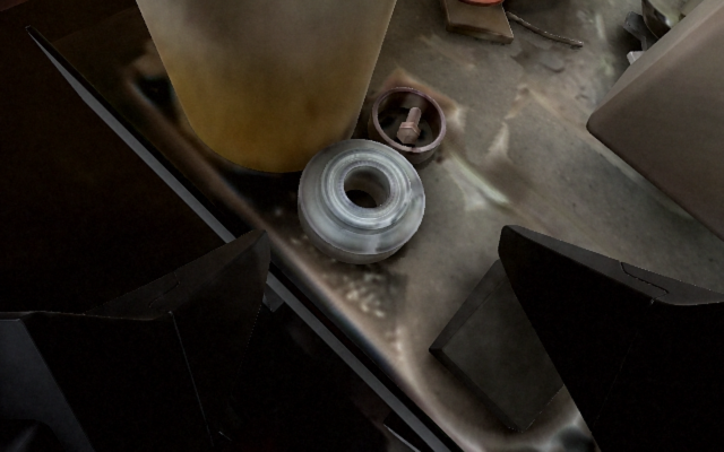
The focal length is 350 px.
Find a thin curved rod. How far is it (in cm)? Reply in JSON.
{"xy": [542, 34], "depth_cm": 20.8}
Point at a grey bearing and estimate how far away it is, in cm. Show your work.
Location: (350, 163)
Edge pixels: (297, 201), (425, 201)
Apparent size = 425 - 297 = 128 px
Actual size ≈ 4.9 cm
Distance from the camera = focal length * actual size / apparent size = 350 * 4.9 / 128 = 13.4 cm
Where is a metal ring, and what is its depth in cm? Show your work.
Location: (406, 96)
Edge pixels: (374, 102), (440, 142)
Apparent size = sqrt((440 - 374)^2 + (142 - 102)^2) = 77 px
Actual size ≈ 3.5 cm
Distance from the camera = focal length * actual size / apparent size = 350 * 3.5 / 77 = 15.9 cm
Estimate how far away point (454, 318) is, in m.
0.134
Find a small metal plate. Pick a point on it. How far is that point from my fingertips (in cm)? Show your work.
Where the fingertips would meet: at (385, 243), depth ≈ 11.2 cm
Small metal plate: at (494, 28), depth ≈ 19.7 cm
Ahead = object depth - fingertip depth = 19.7 - 11.2 = 8.5 cm
Right of the fingertips ≈ 6.8 cm
Down from the fingertips ≈ -11.8 cm
Straight-line distance = sqrt(ahead^2 + right^2 + down^2) = sqrt(8.5^2 + 6.8^2 + (-11.8)^2) = 16.1 cm
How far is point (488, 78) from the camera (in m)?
0.190
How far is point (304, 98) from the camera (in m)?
0.106
